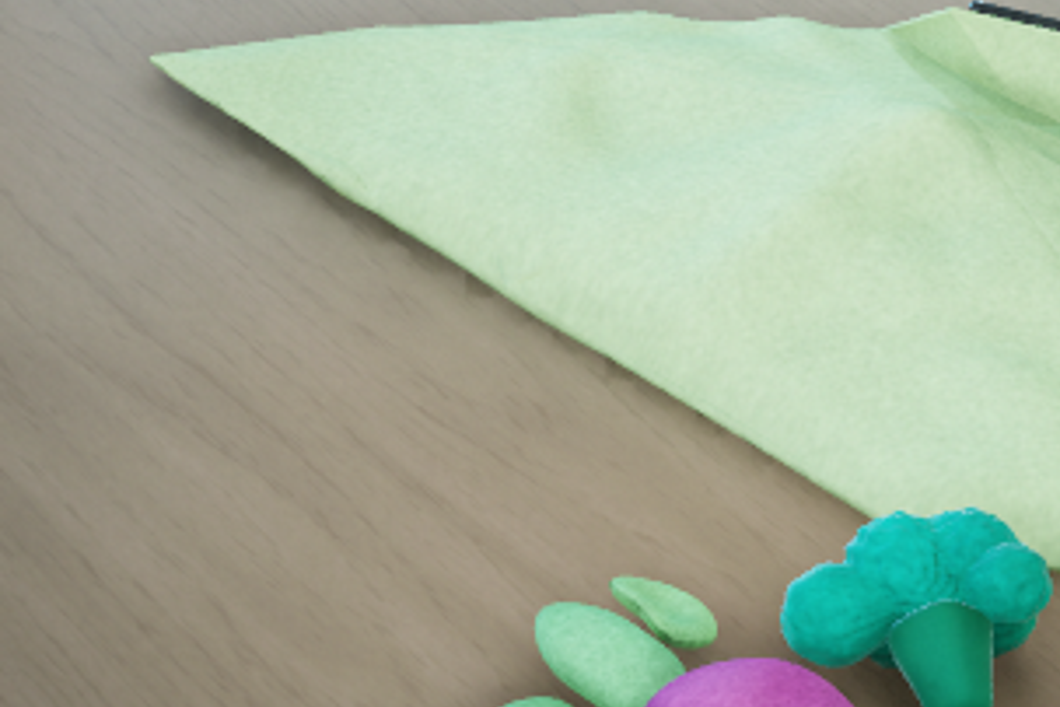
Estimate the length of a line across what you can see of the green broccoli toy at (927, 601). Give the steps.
Real span ≈ 4.2 cm
Edge pixels: (847, 558), (1014, 648)
Span in pixels = sqrt((1014 - 847)^2 + (648 - 558)^2) = 190 px
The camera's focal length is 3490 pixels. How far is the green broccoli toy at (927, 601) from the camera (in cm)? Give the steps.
Distance from the camera = focal length * real span / span in pixels = 3490 * 4.2 / 190 = 77.1 cm
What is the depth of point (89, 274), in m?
0.892
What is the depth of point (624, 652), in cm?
74.8
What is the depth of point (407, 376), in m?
0.865
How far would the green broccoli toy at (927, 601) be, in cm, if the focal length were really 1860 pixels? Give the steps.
Distance from the camera = focal length * real span / span in pixels = 1860 * 4.2 / 190 = 41.1 cm
